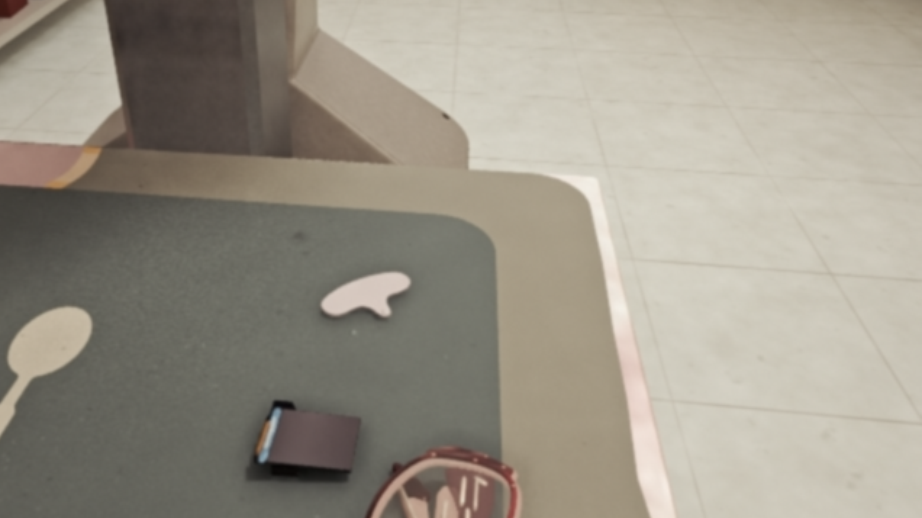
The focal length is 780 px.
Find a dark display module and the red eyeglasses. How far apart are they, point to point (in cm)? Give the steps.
Dark display module: pixel (324, 443), depth ~ 27.2 cm
Red eyeglasses: pixel (432, 502), depth ~ 23.6 cm
Gap across the image ~ 3.5 cm
Depth gap = 27.2 - 23.6 = 3.6 cm
Total distance = sqrt(gap across the image**2 + depth gap**2) = sqrt(3.5**2 + 3.6**2) = 5.0 cm
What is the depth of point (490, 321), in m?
0.333
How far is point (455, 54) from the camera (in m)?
2.138
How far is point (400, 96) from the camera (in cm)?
97.6
